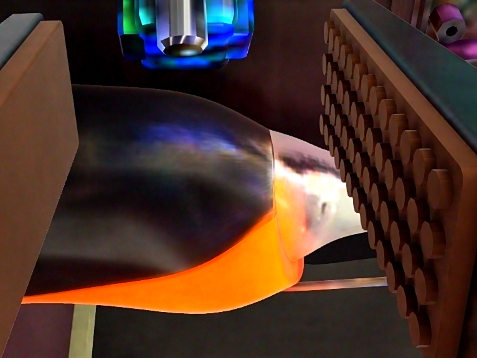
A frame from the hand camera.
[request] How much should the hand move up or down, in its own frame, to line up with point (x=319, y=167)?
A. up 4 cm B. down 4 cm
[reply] B.
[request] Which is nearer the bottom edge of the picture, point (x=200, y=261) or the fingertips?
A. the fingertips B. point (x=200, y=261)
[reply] B.
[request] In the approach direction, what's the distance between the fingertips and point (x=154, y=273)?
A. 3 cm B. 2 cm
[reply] B.
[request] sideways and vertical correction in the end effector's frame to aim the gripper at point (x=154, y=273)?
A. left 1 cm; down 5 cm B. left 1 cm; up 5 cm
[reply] A.
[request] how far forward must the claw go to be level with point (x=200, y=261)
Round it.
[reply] 2 cm
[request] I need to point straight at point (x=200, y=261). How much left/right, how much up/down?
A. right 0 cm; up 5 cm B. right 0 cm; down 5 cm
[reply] B.
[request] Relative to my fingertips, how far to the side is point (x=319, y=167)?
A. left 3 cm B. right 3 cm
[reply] B.
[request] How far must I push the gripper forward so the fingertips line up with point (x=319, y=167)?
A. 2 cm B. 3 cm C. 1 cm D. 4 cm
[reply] D.
